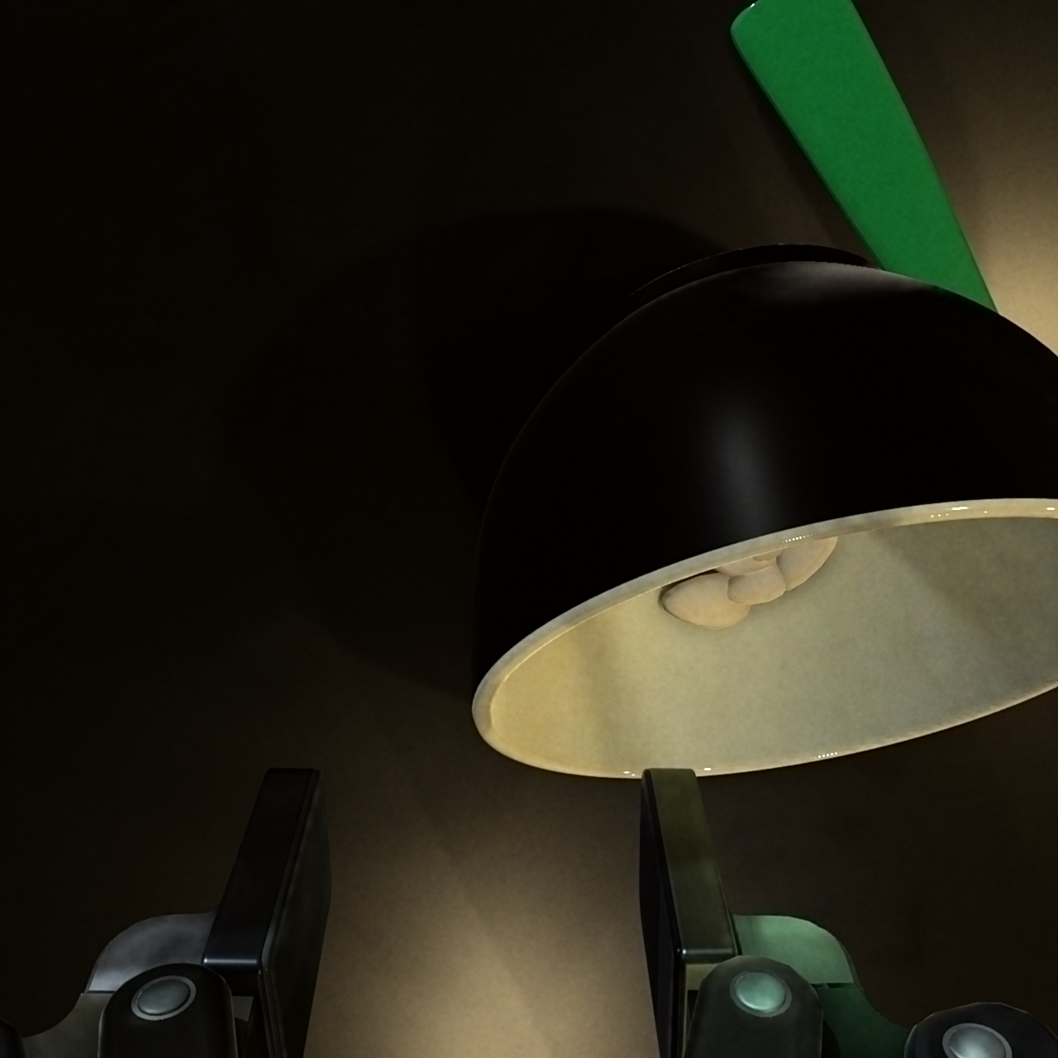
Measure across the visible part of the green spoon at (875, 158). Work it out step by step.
True size ≈ 2.0 cm
Edge pixels: (825, 185), (919, 135)
Size in pixels = √((919 − 825)² + (185 − 135)²) = 106 px
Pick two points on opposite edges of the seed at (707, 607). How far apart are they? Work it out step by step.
True size ≈ 1.2 cm
Edge pixels: (695, 576), (716, 628)
Size in pixels = √((716 − 695)² + (628 − 576)²) = 56 px
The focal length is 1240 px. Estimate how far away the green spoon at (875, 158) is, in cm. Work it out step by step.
Distance from the camera = focal length × true size ÷ size in pixels = 1240 × 2.0 ÷ 106 = 23.4 cm
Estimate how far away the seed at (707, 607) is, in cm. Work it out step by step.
Distance from the camera = focal length × true size ÷ size in pixels = 1240 × 1.2 ÷ 56 = 26.6 cm
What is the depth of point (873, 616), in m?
0.244
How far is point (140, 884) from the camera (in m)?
0.262
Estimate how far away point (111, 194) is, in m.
0.228
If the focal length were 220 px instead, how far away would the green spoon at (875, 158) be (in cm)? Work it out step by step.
Distance from the camera = focal length × true size ÷ size in pixels = 220 × 2.0 ÷ 106 = 4.2 cm
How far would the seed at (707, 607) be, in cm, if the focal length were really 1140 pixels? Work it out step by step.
Distance from the camera = focal length × true size ÷ size in pixels = 1140 × 1.2 ÷ 56 = 24.4 cm
